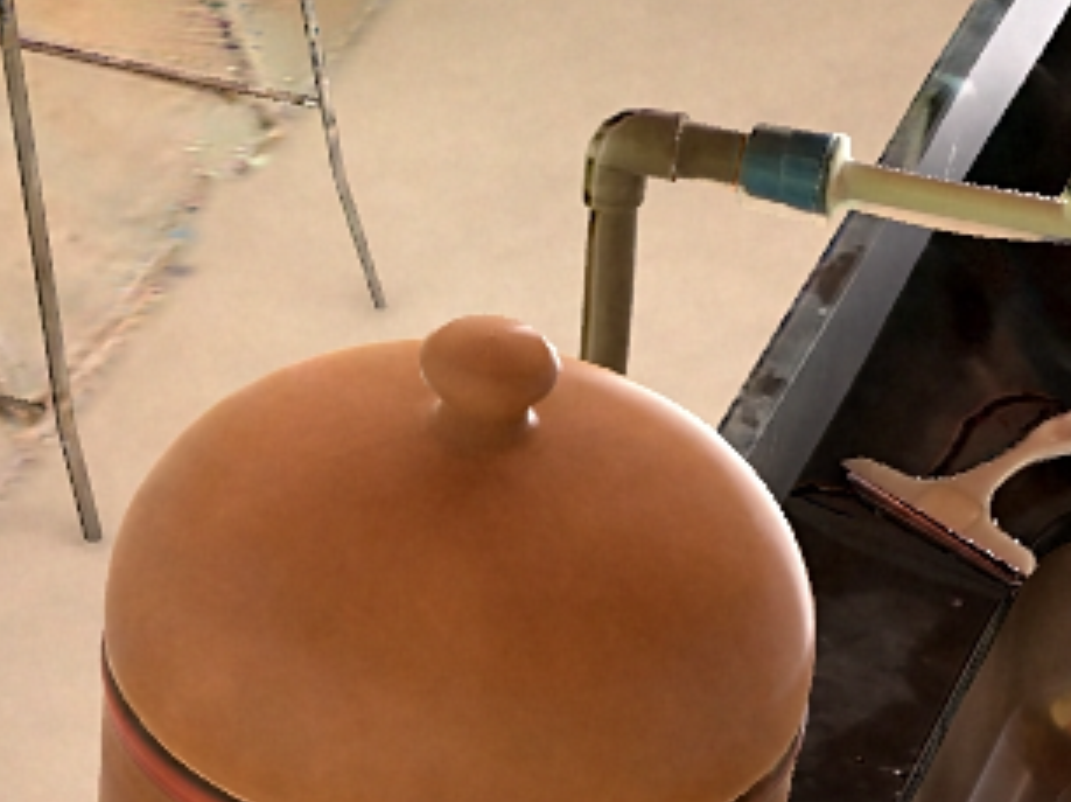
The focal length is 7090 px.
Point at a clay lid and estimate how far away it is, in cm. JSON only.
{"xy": [348, 625], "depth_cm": 222.9}
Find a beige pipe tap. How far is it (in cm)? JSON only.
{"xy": [768, 166], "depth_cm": 309.1}
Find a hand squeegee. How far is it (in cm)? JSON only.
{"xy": [974, 509], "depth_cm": 334.6}
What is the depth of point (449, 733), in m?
2.222
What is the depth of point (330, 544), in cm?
224.4
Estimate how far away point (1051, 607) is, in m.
3.407
